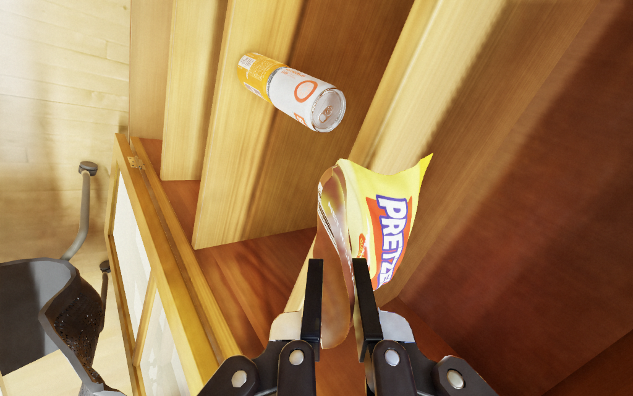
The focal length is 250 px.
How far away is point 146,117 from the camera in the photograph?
3.025 feet

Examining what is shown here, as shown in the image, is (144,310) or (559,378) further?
(144,310)

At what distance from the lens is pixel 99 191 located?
1.07 metres

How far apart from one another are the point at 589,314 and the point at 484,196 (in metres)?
0.24

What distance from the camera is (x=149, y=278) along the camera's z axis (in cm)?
54.6

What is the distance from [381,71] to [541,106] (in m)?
0.33

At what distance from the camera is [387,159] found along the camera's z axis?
9.55 inches

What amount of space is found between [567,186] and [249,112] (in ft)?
1.84

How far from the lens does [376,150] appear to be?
0.725 ft

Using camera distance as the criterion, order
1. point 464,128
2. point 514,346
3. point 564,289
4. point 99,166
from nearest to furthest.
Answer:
point 464,128 → point 564,289 → point 514,346 → point 99,166

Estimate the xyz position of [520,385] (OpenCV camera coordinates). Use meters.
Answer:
(0.389, 0.358, 0.480)

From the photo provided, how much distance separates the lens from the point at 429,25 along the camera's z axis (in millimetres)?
179

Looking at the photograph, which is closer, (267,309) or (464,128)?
(464,128)

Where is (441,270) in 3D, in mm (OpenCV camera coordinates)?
(285, 164, 572)

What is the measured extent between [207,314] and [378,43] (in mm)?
656

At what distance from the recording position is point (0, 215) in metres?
0.91

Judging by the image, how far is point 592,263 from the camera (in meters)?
0.40
